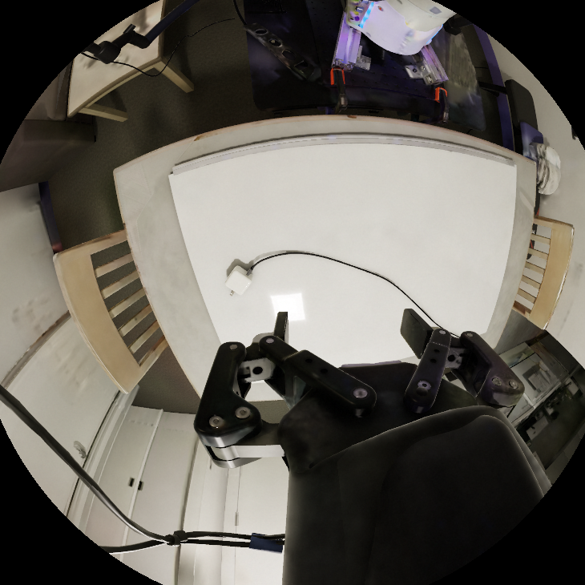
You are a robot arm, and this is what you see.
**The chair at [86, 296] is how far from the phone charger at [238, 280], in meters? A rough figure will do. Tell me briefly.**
Roughly 0.40 meters.

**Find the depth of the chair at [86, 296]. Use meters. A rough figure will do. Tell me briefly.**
About 0.38 meters from the camera.

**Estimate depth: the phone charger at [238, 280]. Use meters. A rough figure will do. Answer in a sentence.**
The camera is 0.44 meters from the phone charger at [238, 280].

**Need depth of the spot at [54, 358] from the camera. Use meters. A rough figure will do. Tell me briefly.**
Somewhere near 0.86 meters.

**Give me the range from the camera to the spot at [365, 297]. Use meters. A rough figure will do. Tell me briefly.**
0.50 meters from the camera.

